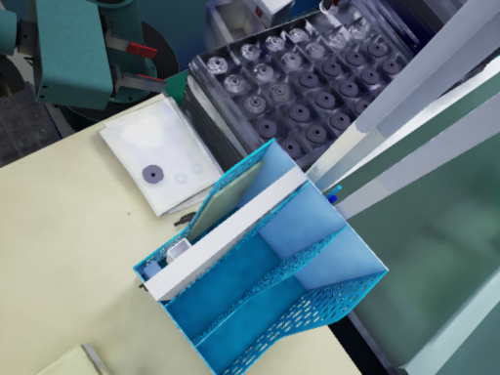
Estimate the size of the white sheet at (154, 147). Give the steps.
Real size ≈ 22.0 cm
Opposite edges: (131, 114), (189, 197)
Size in pixels = sqrt((189 - 131)^2 + (197 - 114)^2) = 101 px
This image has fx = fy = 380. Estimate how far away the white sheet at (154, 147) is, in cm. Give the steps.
Depth = focal length * real size / size in pixels = 380 * 22.0 / 101 = 82.8 cm
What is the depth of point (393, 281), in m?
0.850
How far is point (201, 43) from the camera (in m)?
1.870
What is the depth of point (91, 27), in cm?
46.6
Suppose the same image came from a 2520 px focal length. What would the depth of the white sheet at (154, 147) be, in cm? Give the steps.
Depth = focal length * real size / size in pixels = 2520 * 22.0 / 101 = 548.9 cm
